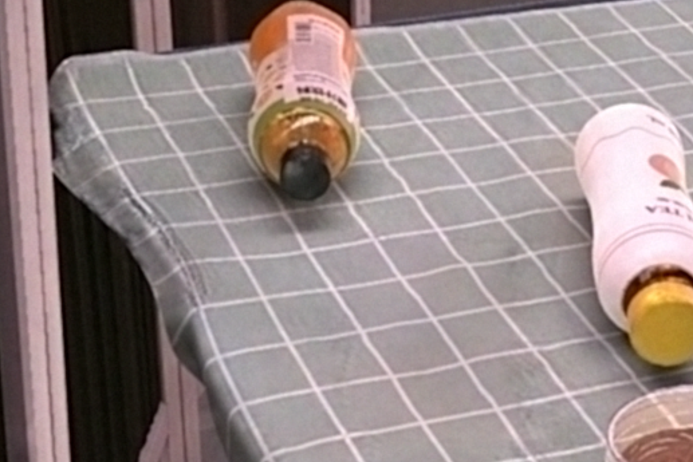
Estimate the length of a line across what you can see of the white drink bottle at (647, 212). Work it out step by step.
True size ≈ 5.4 cm
Edge pixels: (594, 224), (691, 203)
Size in the image = √((691 - 594)² + (224 - 203)²) = 99 px
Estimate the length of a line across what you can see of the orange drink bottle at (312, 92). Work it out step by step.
True size ≈ 5.7 cm
Edge pixels: (256, 92), (350, 92)
Size in the image = 350 - 256 = 94 px
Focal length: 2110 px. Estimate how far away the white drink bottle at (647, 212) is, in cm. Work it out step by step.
Depth = focal length · true size / size in the image = 2110 · 5.4 / 99 = 115.1 cm
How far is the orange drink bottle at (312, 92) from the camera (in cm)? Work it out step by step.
Depth = focal length · true size / size in the image = 2110 · 5.7 / 94 = 127.9 cm
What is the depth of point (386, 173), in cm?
128.3
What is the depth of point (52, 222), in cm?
62.3
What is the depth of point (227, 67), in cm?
142.2
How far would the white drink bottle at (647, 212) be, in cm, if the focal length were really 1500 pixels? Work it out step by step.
Depth = focal length · true size / size in the image = 1500 · 5.4 / 99 = 81.8 cm
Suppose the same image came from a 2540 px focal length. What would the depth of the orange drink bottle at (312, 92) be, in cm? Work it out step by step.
Depth = focal length · true size / size in the image = 2540 · 5.7 / 94 = 154.0 cm
